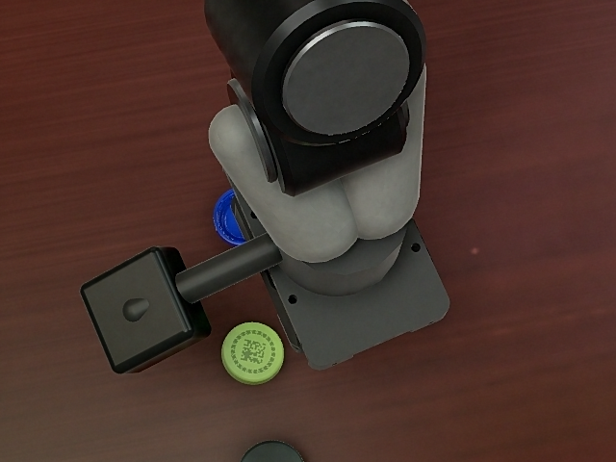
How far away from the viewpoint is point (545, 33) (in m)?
0.993

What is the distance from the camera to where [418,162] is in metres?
0.742

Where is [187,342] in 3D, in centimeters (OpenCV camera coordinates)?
(-5.0, 4.6, 78.7)

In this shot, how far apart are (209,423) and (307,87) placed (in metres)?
0.339

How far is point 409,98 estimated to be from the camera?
0.719 metres

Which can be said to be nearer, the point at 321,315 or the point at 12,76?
the point at 321,315

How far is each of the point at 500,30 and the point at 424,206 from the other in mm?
103

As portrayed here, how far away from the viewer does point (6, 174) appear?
96.3 centimetres

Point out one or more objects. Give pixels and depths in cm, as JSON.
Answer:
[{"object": "yellow green bottle cap", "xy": [255, 348], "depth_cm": 94.0}]

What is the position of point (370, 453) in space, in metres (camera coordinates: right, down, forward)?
(0.031, 0.110, 0.942)

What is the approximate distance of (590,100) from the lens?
0.987 meters

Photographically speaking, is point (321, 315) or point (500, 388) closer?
point (321, 315)

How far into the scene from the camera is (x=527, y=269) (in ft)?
3.169

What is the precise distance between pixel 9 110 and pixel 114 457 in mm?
185

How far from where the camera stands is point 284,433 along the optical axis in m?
0.942

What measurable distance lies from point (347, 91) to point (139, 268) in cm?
17.6

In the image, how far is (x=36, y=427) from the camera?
0.937 m
